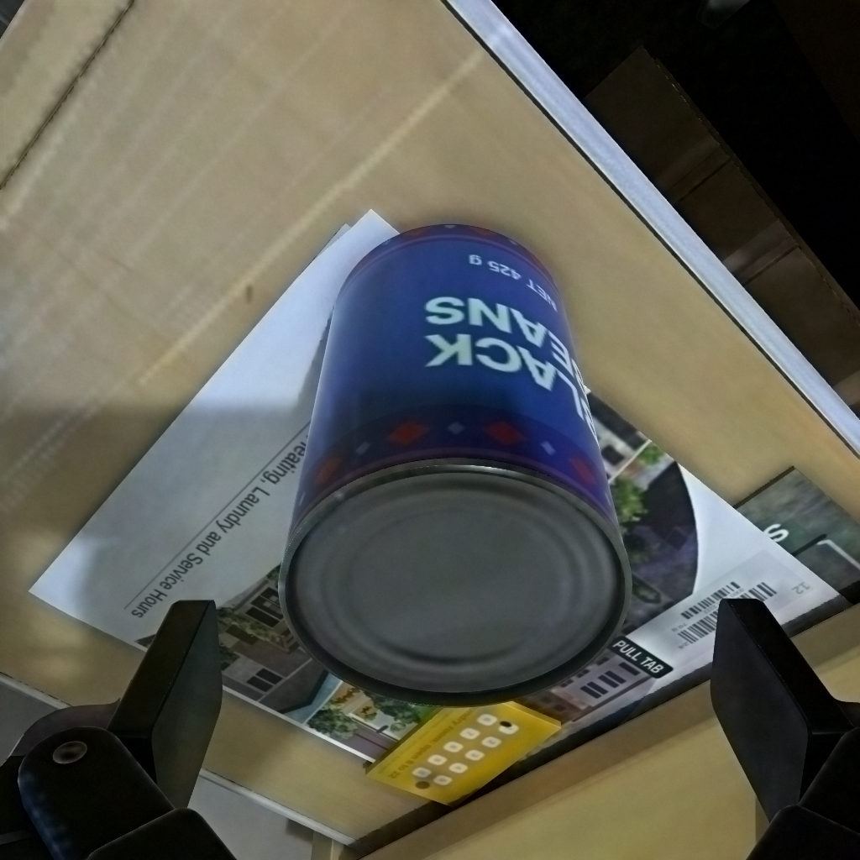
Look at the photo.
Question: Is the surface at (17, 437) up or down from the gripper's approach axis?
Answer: down

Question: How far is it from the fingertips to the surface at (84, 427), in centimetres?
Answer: roughly 18.9 cm

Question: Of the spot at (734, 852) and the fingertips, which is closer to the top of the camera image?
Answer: the fingertips

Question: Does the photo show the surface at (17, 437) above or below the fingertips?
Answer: above

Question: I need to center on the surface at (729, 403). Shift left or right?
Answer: right

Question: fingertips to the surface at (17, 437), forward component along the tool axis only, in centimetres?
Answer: roughly 14.0 cm

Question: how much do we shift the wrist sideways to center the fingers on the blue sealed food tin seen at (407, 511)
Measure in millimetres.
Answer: left by 11 mm

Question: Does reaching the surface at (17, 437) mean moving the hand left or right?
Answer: left

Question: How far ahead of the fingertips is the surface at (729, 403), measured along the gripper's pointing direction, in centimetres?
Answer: roughly 13.4 cm

